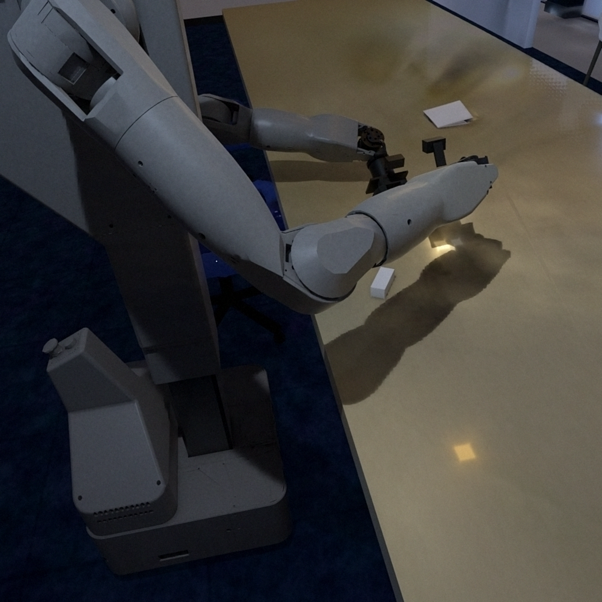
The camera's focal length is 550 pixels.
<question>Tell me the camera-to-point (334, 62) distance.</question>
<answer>8.0 ft.</answer>
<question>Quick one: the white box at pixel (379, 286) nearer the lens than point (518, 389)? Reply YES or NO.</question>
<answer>NO.</answer>
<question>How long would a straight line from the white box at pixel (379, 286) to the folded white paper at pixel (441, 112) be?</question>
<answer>3.3 ft.</answer>
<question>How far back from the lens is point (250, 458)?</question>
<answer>4.8 ft.</answer>
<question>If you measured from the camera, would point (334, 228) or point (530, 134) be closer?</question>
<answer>Point (334, 228).</answer>
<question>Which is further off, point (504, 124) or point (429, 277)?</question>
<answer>Point (504, 124).</answer>
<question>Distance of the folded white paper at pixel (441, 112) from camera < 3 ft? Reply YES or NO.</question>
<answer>NO.</answer>
